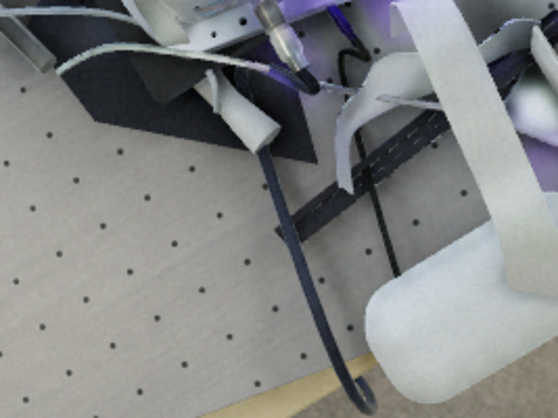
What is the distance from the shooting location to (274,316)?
65.9cm

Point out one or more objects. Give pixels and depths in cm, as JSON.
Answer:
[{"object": "white cylinder", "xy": [251, 118], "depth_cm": 63.6}, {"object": "headset", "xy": [529, 293], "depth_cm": 54.3}]

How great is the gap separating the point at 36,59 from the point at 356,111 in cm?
23.7

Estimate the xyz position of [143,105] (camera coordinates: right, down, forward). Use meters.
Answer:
(-0.101, -0.077, 0.671)

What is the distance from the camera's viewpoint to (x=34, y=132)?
683 millimetres

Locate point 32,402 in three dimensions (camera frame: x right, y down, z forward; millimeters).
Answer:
(-188, 148, 682)

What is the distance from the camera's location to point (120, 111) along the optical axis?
0.673 meters

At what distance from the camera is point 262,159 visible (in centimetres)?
64.5

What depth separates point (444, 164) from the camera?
0.645 meters

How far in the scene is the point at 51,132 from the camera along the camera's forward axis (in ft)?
2.236

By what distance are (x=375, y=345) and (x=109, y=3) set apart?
0.301 metres

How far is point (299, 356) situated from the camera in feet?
2.154

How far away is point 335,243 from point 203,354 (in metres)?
0.128

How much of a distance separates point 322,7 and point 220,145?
12.8 centimetres

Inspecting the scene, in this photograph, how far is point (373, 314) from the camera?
0.569 meters
